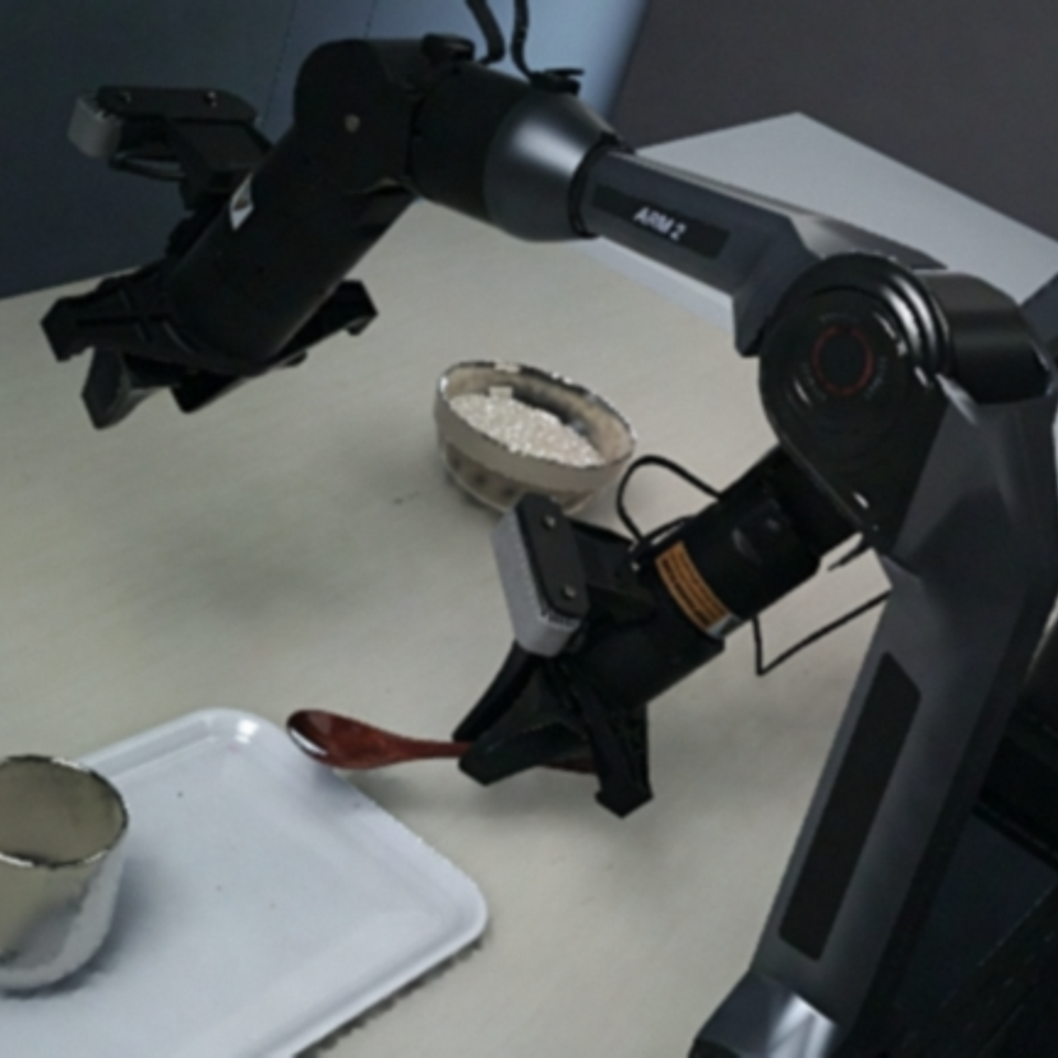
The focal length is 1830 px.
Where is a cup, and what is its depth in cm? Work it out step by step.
Location: (15, 870)
Endpoints: (1, 989), (47, 756)
Size in the image = sqrt((47 - 1)**2 + (989 - 756)**2) = 237 px
True size ~ 9.4 cm
Depth = focal length * true size / size in the image = 1830 * 9.4 / 237 = 72.6 cm
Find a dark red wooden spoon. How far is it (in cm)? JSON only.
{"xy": [326, 728], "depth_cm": 89.7}
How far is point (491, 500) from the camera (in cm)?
123.5
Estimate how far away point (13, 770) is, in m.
0.76
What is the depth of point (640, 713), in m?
0.90
